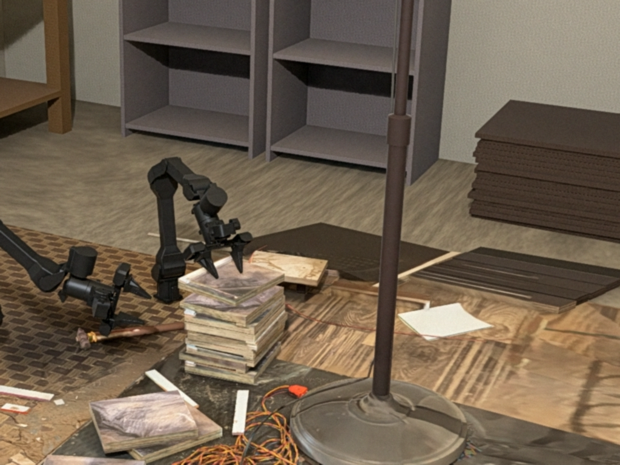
camera-nearest of the dark plank at (432, 280) and the point at (290, 357): point at (290, 357)
the white sheet at (454, 316) observed depth (feet): 10.7
the white strip at (34, 393) z-depth (feet): 9.0
sensor-to-point at (145, 355) distance (feet): 9.7
extra depth of the point at (458, 296) over the point at (211, 394) (feet): 2.2
viewer distance to the point at (562, 308) (feet): 10.9
point-to-point distance the white strip at (34, 393)–the point at (458, 296) (feet): 4.4
